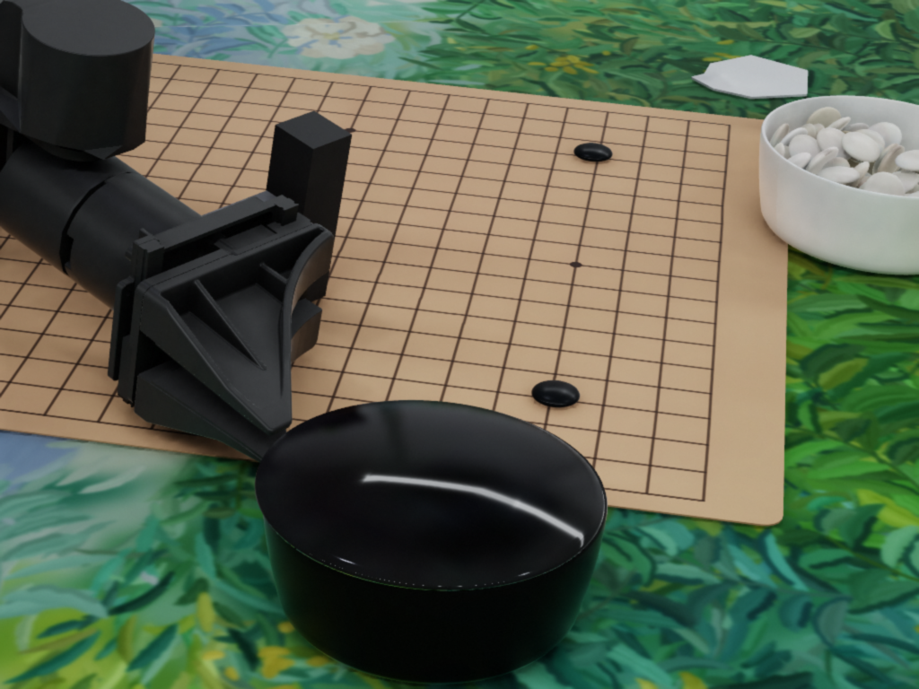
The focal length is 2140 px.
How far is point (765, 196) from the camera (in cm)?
111.9
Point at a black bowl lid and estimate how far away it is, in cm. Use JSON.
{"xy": [418, 520], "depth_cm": 76.6}
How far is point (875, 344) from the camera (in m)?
1.03
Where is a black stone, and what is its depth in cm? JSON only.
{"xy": [542, 389], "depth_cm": 95.8}
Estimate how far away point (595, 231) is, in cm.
111.5
